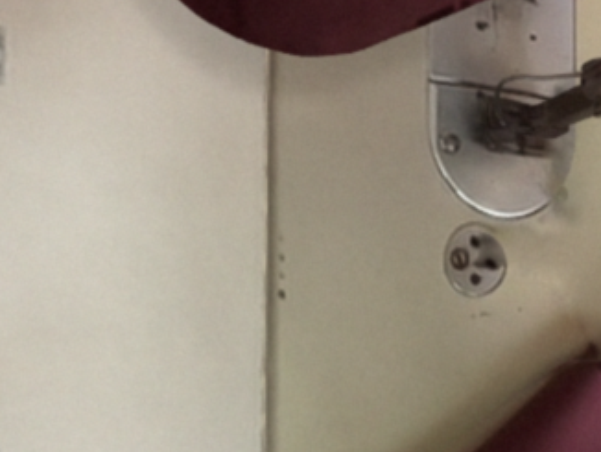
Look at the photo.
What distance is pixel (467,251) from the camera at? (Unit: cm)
Around 13.2 centimeters.
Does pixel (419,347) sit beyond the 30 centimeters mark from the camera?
No.
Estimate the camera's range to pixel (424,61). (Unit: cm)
Around 13.4 centimeters.
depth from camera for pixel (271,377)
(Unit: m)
Around 0.114 meters.
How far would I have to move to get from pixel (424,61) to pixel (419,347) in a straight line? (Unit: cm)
Around 9.4 centimeters.
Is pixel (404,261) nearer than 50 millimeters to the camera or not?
No.
